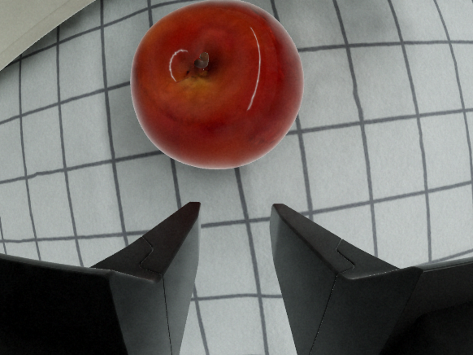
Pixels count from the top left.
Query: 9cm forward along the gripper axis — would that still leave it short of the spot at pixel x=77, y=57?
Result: yes
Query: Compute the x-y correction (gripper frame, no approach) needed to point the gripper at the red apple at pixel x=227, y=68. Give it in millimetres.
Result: left by 3mm, up by 50mm
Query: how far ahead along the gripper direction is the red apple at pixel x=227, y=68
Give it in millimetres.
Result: 18mm
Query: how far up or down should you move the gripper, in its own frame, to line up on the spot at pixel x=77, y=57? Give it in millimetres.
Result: up by 59mm
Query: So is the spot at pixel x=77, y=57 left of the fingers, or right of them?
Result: left
